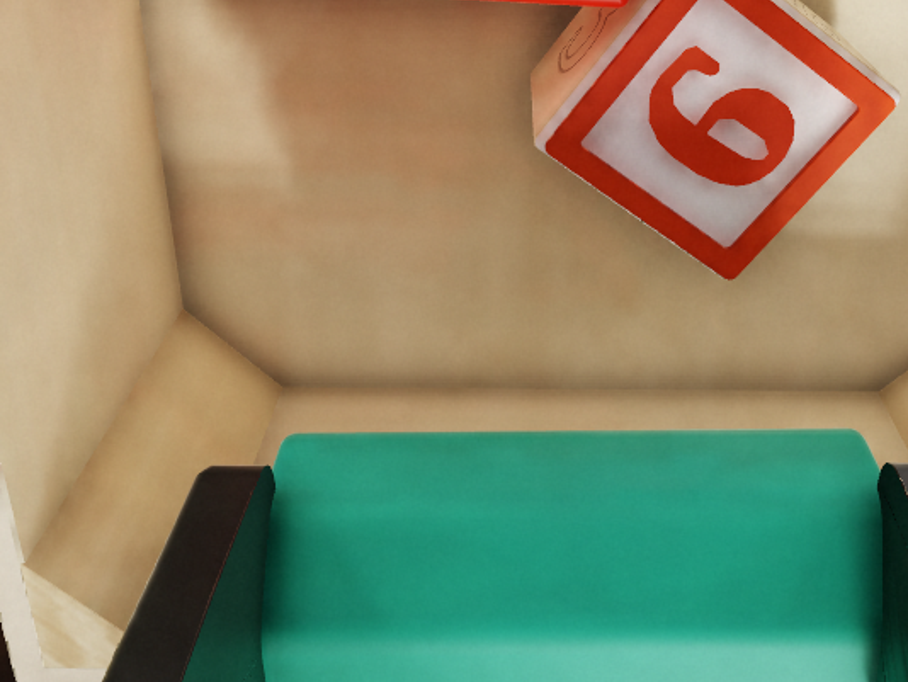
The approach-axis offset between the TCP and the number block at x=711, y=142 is 3.1 cm.
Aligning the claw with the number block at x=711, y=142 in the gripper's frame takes 1.6 cm right and 3.0 cm up.
